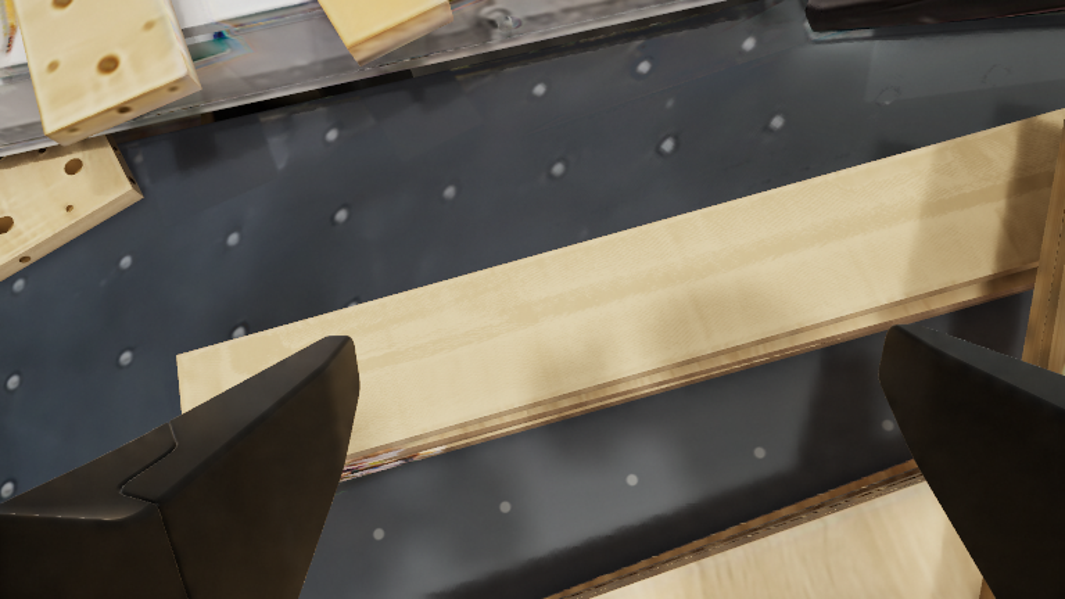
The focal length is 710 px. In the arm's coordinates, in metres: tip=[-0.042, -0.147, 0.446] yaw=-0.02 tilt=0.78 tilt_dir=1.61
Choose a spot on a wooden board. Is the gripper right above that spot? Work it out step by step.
Wooden board: pixel (1051, 225)
Where the gripper would land: (601, 498)
Error right in the image ≈ 0.225 m
Error up in the image ≈ 0.116 m
Image right, in the arm's axes = (cos(yaw), sin(yaw)) = (cos(-0.02), sin(-0.02)) = (1.000, -0.020)
Image up, in the arm's axes = (-sin(yaw), cos(yaw)) = (0.020, 1.000)
Move = error right · image right + error up · image up = 0.225 · (1.000, -0.020) + 0.116 · (0.020, 1.000) = (0.227, 0.112) m
New position = tip + move = (-0.042, -0.147) + (0.227, 0.112) = (0.185, -0.035) m
Distance to move = √(0.227² + 0.112²) = 0.253 m
Lined up (within 0.02 m)? 0.253 ≥ 0.02, so no
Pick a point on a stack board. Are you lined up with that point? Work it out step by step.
Stack board: pixel (847, 330)
Where the gripper would land: (601, 498)
Error right in the image ≈ 0.151 m
Error up in the image ≈ 0.090 m
Image right, in the arm's axes = (cos(yaw), sin(yaw)) = (cos(-0.02), sin(-0.02)) = (1.000, -0.020)
Image up, in the arm's axes = (-sin(yaw), cos(yaw)) = (0.020, 1.000)
Move = error right · image right + error up · image up = 0.151 · (1.000, -0.020) + 0.090 · (0.020, 1.000) = (0.153, 0.087) m
New position = tip + move = (-0.042, -0.147) + (0.153, 0.087) = (0.111, -0.060) m
Distance to move = √(0.153² + 0.087²) = 0.176 m
Lined up (within 0.02 m)? 0.176 ≥ 0.02, so no
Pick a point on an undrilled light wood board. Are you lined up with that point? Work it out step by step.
Undrilled light wood board: pixel (881, 239)
Where the gripper would land: (601, 498)
Error right in the image ≈ 0.173 m
Error up in the image ≈ 0.141 m
Image right, in the arm's axes = (cos(yaw), sin(yaw)) = (cos(-0.02), sin(-0.02)) = (1.000, -0.020)
Image up, in the arm's axes = (-sin(yaw), cos(yaw)) = (0.020, 1.000)
Move = error right · image right + error up · image up = 0.173 · (1.000, -0.020) + 0.141 · (0.020, 1.000) = (0.176, 0.138) m
New position = tip + move = (-0.042, -0.147) + (0.176, 0.138) = (0.134, -0.009) m
Distance to move = √(0.176² + 0.138²) = 0.224 m
Lined up (within 0.02 m)? 0.224 ≥ 0.02, so no
